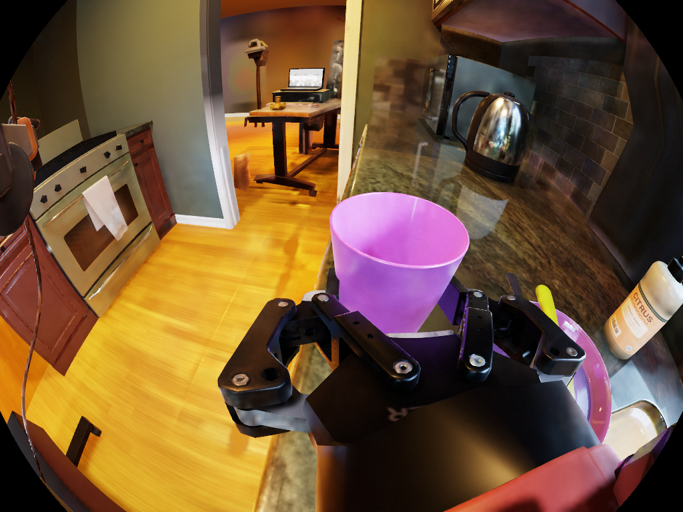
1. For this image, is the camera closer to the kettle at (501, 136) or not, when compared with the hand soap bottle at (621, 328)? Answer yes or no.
no
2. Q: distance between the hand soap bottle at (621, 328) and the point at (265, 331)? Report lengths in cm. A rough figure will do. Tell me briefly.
About 38 cm, straight-line.
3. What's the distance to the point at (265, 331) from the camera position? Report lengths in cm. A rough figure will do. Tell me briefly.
Estimated at 9 cm.
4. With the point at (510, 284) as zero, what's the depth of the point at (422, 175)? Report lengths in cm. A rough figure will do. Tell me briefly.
Around 27 cm deeper.
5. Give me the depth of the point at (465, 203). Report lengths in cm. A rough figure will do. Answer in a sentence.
It's roughly 42 cm from the lens.
